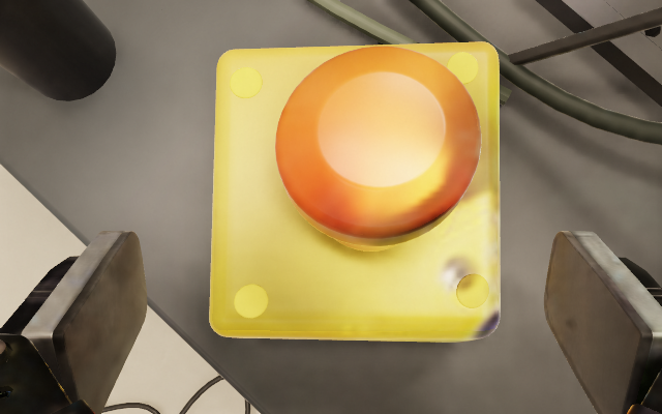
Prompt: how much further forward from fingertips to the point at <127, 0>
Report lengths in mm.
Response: 96 mm from the fingertips.

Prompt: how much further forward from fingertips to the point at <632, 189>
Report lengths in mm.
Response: 59 mm from the fingertips.

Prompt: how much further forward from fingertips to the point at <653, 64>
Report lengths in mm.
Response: 72 mm from the fingertips.

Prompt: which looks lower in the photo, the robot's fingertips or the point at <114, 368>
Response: The point at <114, 368> is lower in the photo.

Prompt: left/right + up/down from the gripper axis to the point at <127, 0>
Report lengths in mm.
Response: Shift 73 mm to the left and 44 mm up.

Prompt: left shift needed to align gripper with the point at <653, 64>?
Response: No.

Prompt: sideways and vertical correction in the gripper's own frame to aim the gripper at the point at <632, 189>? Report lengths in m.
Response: The sideways and vertical offset from the gripper's axis to the point at <632, 189> is 0.096 m to the right and 0.012 m down.

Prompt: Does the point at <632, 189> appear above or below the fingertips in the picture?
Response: The point at <632, 189> appears above the fingertips in the picture.

